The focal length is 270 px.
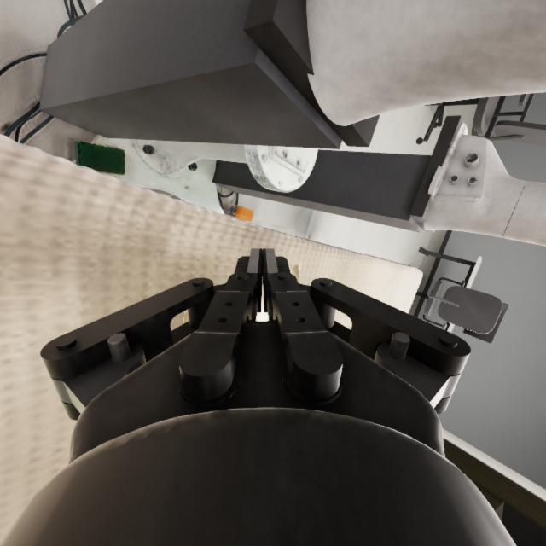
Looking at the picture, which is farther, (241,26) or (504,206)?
(504,206)

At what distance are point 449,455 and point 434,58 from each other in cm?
150.9

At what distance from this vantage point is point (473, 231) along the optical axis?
560 mm

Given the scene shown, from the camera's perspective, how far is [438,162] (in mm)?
539

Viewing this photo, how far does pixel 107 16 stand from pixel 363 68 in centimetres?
41.8

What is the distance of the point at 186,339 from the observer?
8.1 centimetres

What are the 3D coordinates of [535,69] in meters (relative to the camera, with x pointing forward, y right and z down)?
(0.143, 0.141, -0.109)

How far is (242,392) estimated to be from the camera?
0.210 feet

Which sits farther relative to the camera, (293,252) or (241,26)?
(293,252)

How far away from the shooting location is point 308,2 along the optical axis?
0.169m

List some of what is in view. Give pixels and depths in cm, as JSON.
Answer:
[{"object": "dark green block", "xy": [84, 155], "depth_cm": 67.8}]

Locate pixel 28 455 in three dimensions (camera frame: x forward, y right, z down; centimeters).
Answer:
(15.7, -14.4, 10.8)

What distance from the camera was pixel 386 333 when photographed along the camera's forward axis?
0.293ft

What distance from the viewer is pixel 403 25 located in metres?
0.154

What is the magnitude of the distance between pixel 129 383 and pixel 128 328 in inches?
0.91

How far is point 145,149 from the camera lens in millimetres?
777

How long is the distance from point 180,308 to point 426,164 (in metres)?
0.636

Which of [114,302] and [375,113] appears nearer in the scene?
[114,302]
